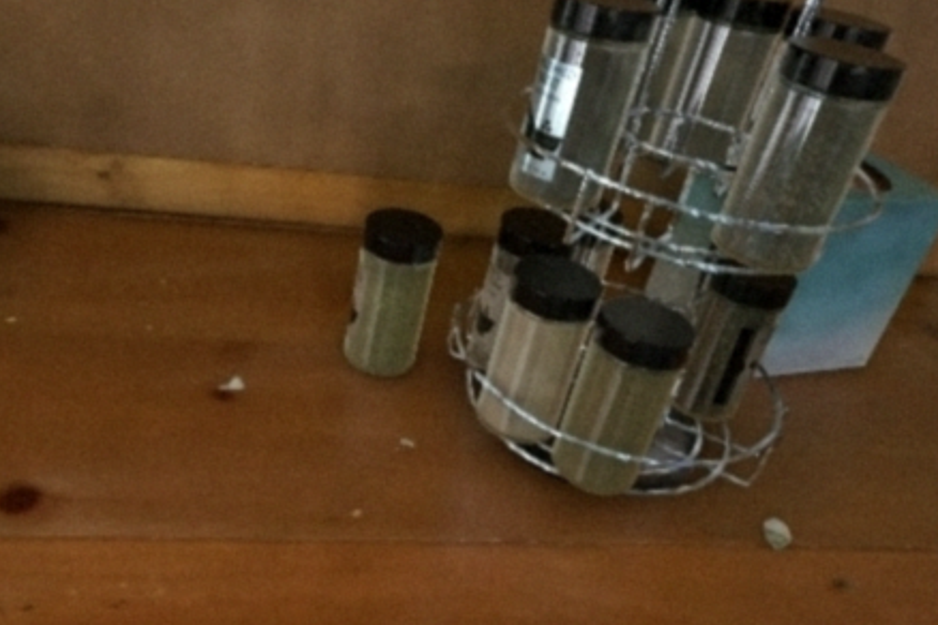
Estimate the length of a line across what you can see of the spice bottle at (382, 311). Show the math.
Real span ≈ 4.3 cm
Edge pixels: (351, 305), (423, 320)
Span in pixels = √((423 - 351)² + (320 - 305)²) = 74 px
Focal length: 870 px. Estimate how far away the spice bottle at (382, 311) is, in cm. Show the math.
Depth = focal length × real span / span in pixels = 870 × 4.3 / 74 = 50.6 cm
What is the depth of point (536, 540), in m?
0.42
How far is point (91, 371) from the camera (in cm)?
47.7
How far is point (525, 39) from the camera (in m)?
0.61
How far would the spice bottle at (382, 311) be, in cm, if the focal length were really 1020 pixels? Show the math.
Depth = focal length × real span / span in pixels = 1020 × 4.3 / 74 = 59.3 cm
